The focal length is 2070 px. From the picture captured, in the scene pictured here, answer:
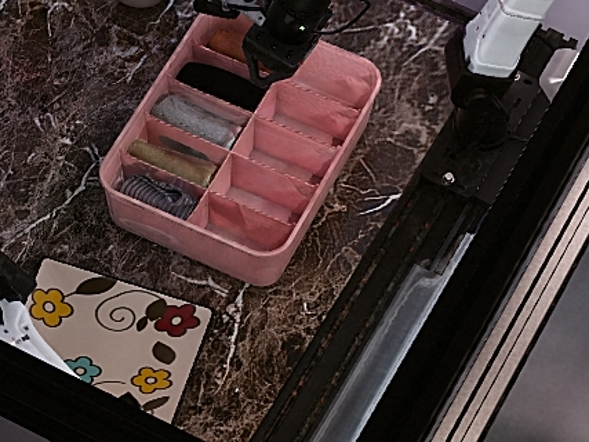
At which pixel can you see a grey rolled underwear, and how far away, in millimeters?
[184,118], 2393 millimeters

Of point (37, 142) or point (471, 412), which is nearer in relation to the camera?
point (471, 412)

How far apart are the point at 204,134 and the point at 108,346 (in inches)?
10.87

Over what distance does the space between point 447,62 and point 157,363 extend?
1.573ft

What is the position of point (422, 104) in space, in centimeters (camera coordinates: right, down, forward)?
(15.5, -14.1, 250.1)

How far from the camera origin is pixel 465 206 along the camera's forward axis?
7.973ft

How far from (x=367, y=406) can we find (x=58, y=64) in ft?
1.935

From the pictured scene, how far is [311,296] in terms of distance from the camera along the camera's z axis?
2.341m

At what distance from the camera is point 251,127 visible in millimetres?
2405

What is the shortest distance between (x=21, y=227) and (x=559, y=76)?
0.884 m

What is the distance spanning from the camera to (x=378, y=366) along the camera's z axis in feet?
7.517

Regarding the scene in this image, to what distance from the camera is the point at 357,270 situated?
2363 mm

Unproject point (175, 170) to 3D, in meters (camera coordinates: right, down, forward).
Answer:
(-0.135, -0.057, 2.356)

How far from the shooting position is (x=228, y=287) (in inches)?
92.20

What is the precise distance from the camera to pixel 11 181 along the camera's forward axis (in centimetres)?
240.9

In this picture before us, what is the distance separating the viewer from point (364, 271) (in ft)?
7.755

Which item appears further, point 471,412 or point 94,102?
point 94,102

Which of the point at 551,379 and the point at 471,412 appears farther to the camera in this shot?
the point at 551,379
